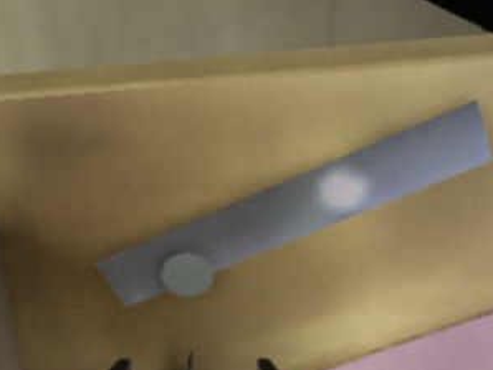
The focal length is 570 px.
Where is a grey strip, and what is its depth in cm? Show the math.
Location: (227, 241)
Opposite edges: (107, 280), (484, 130)
Span in pixels = √((484 − 107)² + (280 − 130)²) = 406 px
Actual span ≈ 11.5 cm
Depth = focal length × actual span ÷ span in pixels = 570 × 11.5 ÷ 406 = 16.1 cm
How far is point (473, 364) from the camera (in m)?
0.19
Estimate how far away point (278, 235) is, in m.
0.17
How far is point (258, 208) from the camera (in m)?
0.16
